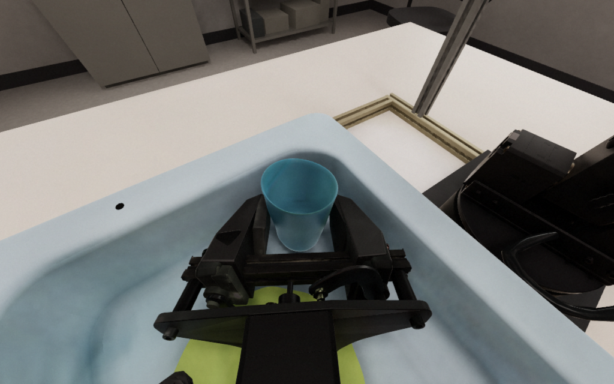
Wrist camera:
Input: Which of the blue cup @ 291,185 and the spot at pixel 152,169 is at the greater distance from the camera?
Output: spot at pixel 152,169
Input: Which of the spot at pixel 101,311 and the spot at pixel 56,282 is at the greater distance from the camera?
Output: spot at pixel 101,311
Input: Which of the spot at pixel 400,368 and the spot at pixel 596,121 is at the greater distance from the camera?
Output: spot at pixel 596,121
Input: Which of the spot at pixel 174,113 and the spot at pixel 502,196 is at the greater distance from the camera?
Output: spot at pixel 174,113
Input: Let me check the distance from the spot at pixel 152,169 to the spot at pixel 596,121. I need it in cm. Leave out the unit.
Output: 76.0
